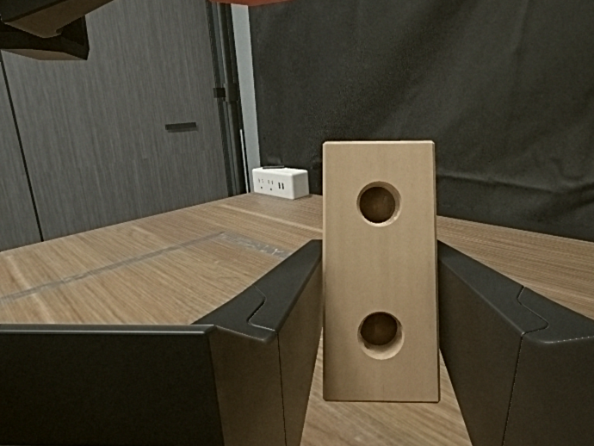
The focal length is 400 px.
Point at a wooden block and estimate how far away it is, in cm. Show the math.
Pixel: (373, 232)
Endpoints: (381, 141), (381, 402)
Size in the image = 402 - 141 = 261 px
Real size: about 5.9 cm
Distance = focal length * real size / size in the image = 400 * 5.9 / 261 = 9.0 cm
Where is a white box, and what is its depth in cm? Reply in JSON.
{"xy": [285, 185], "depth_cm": 79.8}
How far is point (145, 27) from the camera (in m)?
1.631
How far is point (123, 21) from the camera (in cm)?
157.1
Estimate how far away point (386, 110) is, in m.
0.728
